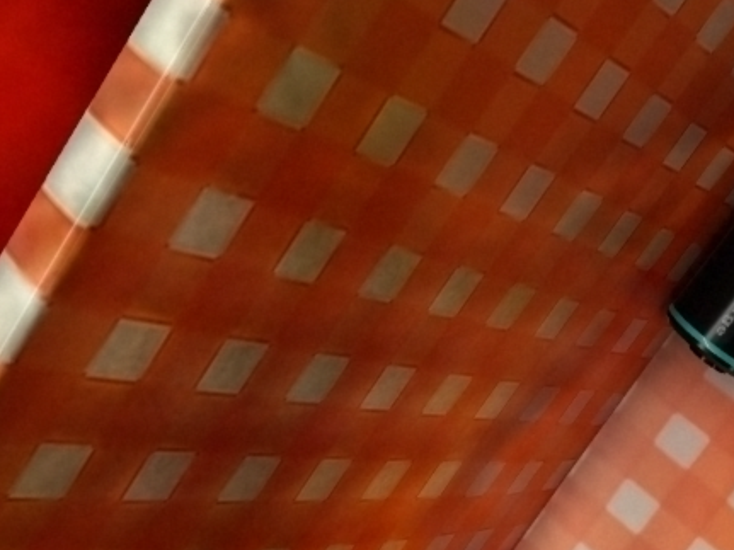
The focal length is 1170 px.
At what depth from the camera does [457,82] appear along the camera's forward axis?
3.30 inches

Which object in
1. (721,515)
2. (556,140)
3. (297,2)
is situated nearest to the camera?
(297,2)

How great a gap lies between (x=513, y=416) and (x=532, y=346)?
0.037 feet

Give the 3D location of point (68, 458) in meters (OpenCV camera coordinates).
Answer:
(-0.021, 0.013, 0.082)

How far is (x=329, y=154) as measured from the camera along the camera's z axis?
0.261ft

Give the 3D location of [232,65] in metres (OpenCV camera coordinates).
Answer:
(-0.008, -0.013, 0.070)

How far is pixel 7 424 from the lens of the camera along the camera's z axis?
7.6 centimetres

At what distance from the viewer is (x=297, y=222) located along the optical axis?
8.2cm

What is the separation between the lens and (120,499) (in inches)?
3.47

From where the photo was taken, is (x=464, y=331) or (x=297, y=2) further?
(x=464, y=331)

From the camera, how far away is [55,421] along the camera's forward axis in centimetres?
7.8

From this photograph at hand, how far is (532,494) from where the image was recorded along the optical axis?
0.148m

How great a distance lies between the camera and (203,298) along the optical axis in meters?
0.080

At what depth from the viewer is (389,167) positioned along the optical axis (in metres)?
0.085

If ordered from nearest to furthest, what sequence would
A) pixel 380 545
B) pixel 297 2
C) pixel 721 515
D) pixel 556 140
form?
pixel 297 2, pixel 556 140, pixel 380 545, pixel 721 515

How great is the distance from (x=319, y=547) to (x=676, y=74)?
0.182 ft

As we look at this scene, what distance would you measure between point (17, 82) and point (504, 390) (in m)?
0.057

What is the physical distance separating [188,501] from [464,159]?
35 millimetres

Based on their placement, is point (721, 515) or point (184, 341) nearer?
point (184, 341)

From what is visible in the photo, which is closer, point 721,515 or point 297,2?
point 297,2

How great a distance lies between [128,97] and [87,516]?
0.112ft

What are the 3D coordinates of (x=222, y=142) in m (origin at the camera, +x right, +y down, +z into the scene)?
(-0.009, -0.008, 0.073)

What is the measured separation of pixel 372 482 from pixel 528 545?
1.96 inches
